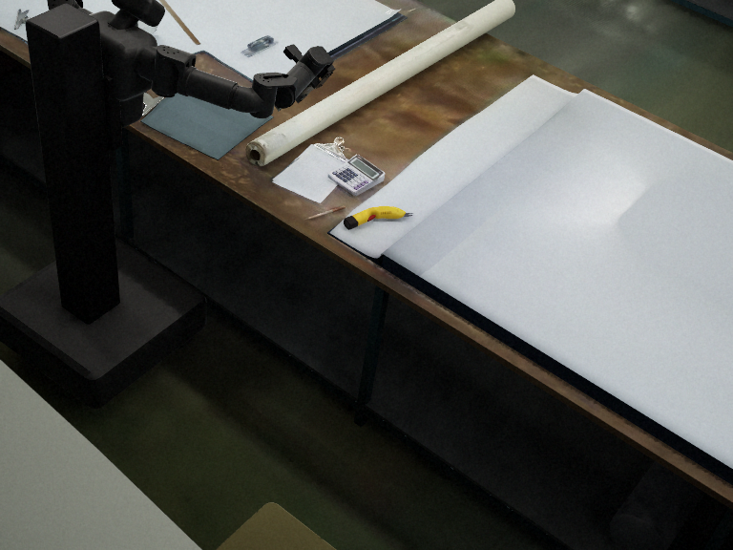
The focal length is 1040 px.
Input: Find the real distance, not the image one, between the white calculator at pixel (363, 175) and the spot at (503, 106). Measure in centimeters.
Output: 78 cm
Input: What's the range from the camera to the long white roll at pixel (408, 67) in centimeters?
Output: 409 cm
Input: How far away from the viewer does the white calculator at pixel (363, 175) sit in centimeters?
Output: 364 cm
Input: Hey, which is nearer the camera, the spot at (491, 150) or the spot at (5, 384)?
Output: The spot at (5, 384)
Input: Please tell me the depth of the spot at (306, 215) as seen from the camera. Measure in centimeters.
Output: 349 cm
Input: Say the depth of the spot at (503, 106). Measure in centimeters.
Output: 409 cm
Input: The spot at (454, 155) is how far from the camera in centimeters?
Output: 382 cm
